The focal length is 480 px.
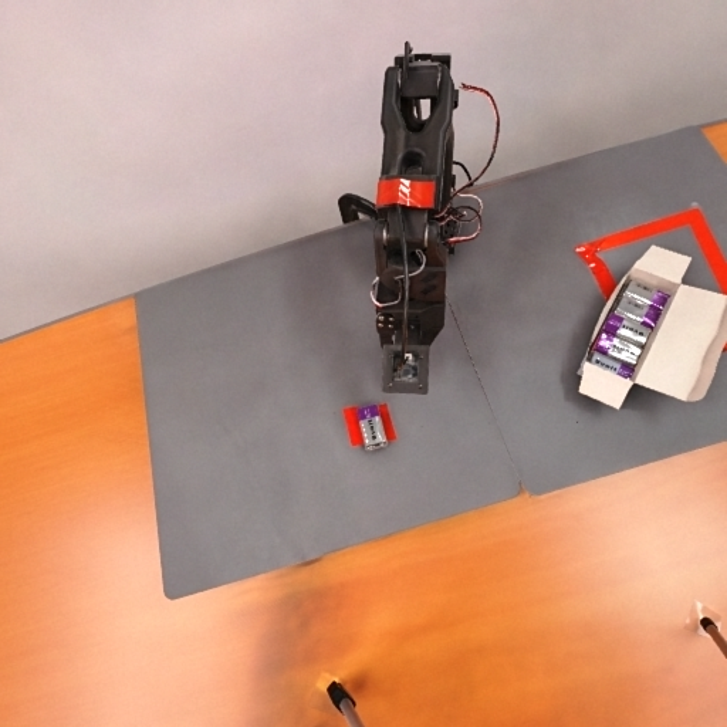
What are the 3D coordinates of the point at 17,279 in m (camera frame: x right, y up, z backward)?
(-0.586, 0.143, -0.817)

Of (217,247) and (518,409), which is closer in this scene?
(518,409)

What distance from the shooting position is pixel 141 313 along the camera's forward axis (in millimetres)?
656

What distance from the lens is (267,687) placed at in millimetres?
469

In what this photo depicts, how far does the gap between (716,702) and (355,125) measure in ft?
2.549

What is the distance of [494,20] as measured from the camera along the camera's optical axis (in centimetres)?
62.2

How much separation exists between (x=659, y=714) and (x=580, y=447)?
0.779 ft

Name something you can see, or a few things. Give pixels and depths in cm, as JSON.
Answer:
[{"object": "white open box", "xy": [693, 351], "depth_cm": 49.2}]

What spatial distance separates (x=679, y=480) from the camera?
49.0 cm

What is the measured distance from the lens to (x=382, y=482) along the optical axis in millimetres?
527

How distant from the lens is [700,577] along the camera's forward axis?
456mm

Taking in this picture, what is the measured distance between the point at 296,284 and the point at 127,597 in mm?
411

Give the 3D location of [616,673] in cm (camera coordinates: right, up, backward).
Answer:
(22.9, -28.1, -43.6)

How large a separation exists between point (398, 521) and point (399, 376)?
0.536 ft

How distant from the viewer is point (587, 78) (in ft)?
2.429

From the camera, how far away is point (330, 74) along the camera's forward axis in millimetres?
632

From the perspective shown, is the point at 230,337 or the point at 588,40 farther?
the point at 588,40

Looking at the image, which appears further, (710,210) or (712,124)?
(712,124)
